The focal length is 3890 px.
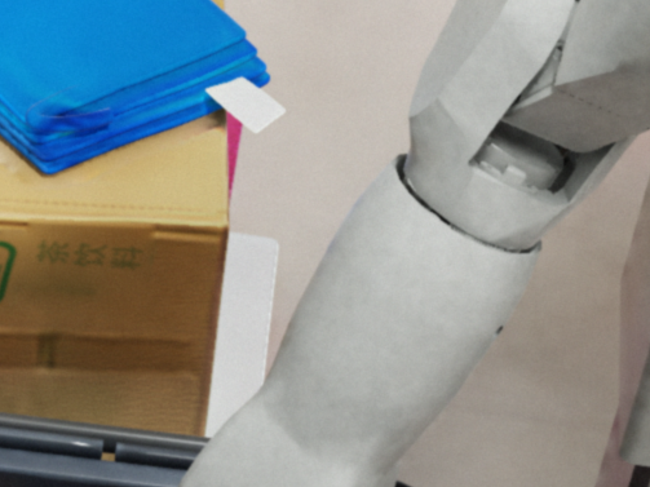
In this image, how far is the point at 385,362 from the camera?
2.108m

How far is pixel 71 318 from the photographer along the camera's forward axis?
2334 mm

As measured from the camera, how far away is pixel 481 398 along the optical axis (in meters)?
3.409

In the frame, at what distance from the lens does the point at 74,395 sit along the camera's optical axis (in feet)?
7.816

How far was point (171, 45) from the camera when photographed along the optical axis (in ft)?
7.720

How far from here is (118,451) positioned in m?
2.299

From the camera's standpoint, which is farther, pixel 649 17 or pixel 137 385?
pixel 137 385

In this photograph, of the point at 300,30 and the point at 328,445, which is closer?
the point at 328,445

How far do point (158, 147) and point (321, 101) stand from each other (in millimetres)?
1322

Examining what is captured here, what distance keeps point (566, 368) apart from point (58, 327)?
46.14 inches

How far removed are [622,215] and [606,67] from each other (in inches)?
63.72

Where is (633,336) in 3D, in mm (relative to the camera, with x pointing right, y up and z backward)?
(191, -57, -2403)

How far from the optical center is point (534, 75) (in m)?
2.032

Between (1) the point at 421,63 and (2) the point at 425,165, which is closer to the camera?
(2) the point at 425,165

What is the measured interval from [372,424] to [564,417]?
1293mm

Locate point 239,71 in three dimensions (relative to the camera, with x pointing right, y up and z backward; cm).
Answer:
(-5.2, 10.4, -236.5)

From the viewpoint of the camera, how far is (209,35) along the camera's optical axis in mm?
2366
